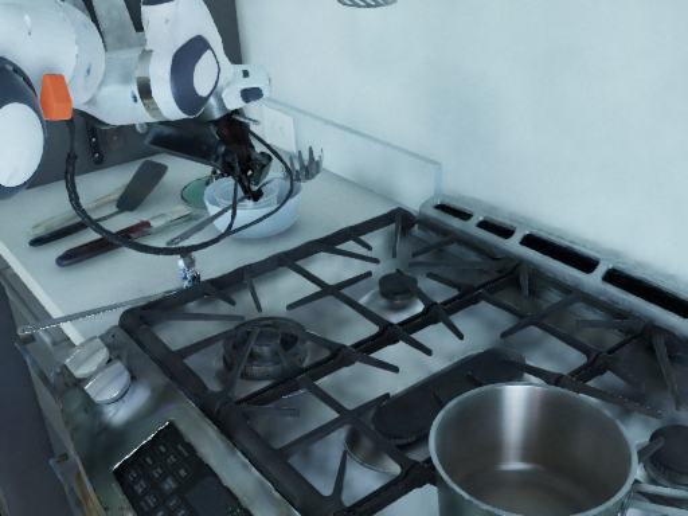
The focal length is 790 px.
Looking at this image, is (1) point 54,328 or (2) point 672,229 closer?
(2) point 672,229

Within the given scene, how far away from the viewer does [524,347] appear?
1105 mm

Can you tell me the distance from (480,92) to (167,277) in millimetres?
580

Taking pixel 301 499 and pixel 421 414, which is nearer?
pixel 301 499

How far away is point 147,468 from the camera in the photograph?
0.880 metres

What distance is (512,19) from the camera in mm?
1144

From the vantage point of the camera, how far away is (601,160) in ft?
3.600

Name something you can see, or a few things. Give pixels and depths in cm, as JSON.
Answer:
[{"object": "steel ladle", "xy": [190, 277], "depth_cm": 119.8}, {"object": "pasta server", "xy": [311, 171], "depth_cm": 137.1}, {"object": "range knob", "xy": [117, 379], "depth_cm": 97.9}, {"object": "spatula", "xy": [133, 190], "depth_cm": 154.0}]

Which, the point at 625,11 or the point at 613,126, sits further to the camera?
the point at 613,126

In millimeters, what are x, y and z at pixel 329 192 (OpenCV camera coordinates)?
(-28, -127, 1543)

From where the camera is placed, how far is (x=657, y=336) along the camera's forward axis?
0.977 meters

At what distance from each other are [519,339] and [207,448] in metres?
0.484

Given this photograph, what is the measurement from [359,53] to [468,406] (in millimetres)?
899

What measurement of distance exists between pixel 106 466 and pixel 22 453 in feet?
3.612

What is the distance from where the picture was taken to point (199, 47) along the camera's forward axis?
3.277ft

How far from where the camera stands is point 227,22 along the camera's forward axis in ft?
5.815

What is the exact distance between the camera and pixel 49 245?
1.404m

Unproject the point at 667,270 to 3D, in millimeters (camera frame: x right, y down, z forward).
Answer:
(437, 17, 1068)
